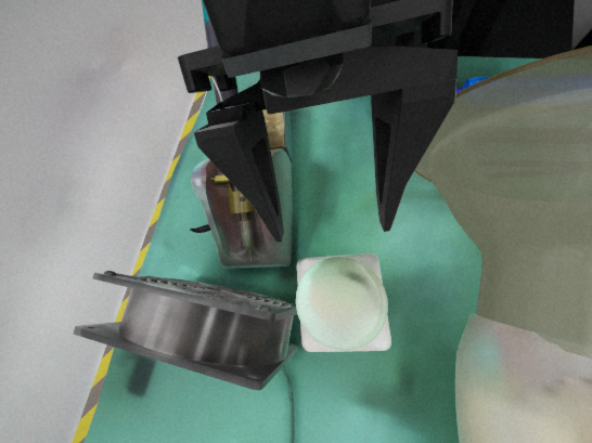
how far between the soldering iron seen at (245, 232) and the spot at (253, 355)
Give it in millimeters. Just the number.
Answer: 109
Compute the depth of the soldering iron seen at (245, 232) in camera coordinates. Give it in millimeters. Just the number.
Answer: 249
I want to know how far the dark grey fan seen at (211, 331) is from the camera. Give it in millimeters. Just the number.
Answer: 158
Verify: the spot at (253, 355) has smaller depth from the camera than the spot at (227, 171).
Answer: No.
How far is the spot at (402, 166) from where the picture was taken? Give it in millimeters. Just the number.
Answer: 127
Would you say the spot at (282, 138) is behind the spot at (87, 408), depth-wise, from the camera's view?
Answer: No.
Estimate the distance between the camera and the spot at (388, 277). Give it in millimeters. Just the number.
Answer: 264
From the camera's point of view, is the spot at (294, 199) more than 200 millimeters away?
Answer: Yes.
